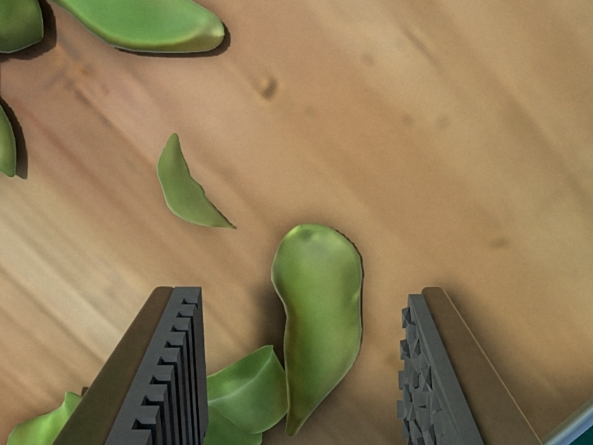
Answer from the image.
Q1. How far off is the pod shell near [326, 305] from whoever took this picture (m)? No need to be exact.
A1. approx. 0.13 meters

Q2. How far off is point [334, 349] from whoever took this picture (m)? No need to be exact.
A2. approx. 0.14 meters

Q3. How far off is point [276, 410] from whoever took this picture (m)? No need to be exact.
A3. approx. 0.15 meters

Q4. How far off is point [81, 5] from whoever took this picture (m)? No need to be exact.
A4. approx. 0.12 meters

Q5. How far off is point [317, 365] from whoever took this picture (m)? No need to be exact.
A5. approx. 0.14 meters

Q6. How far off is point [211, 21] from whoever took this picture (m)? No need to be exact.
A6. approx. 0.12 meters

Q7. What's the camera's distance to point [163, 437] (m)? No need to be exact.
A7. approx. 0.07 meters

